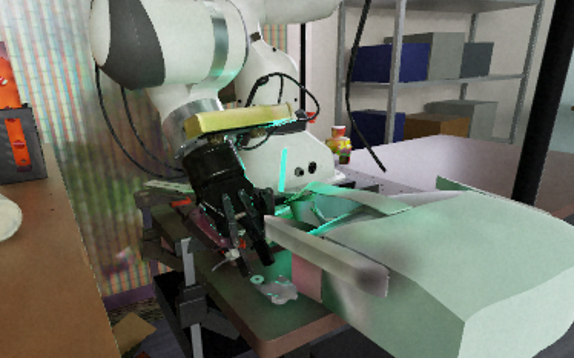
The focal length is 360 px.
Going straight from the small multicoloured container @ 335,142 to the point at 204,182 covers 619 mm.
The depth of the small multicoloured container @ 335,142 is 1012 mm.
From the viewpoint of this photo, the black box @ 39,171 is 649 mm away.
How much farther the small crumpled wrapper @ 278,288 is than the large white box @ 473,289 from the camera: 126 mm.
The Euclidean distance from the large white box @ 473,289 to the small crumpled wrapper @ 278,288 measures 208 mm.
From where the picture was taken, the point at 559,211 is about 704 mm away.
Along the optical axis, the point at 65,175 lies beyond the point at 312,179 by 578 mm.
